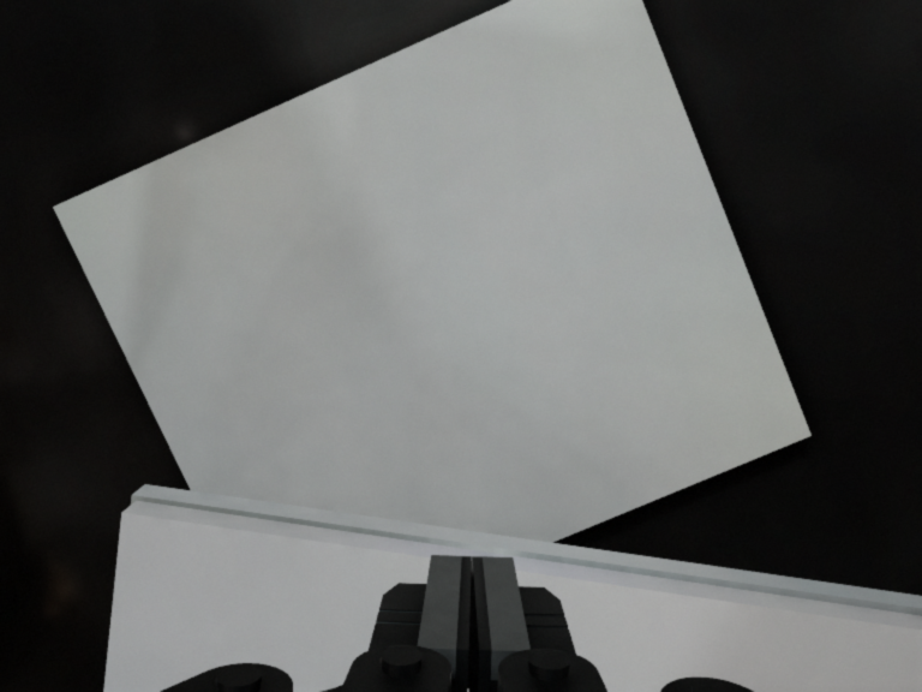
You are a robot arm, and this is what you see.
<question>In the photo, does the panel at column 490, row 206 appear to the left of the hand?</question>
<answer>no</answer>
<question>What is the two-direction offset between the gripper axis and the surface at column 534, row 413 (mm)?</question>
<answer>right by 32 mm, then down by 23 mm</answer>
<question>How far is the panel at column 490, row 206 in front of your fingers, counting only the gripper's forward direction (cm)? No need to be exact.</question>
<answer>28 cm</answer>
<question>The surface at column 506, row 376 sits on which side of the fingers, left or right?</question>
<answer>right</answer>
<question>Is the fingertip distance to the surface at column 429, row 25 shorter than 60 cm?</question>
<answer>yes</answer>
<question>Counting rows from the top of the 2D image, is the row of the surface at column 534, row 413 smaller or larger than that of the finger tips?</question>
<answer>smaller</answer>
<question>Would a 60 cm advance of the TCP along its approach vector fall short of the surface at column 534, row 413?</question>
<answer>no</answer>
